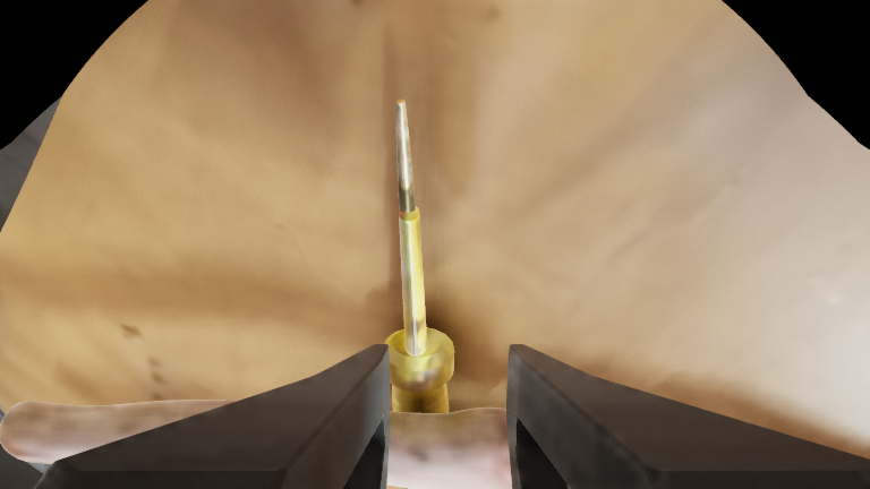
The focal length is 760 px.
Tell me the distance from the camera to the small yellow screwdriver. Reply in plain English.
Close to 6 inches.
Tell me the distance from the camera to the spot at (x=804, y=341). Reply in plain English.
Close to 6 inches.
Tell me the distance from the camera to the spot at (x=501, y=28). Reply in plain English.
Close to 5 inches.
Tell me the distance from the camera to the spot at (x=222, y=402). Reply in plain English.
Close to 7 inches.
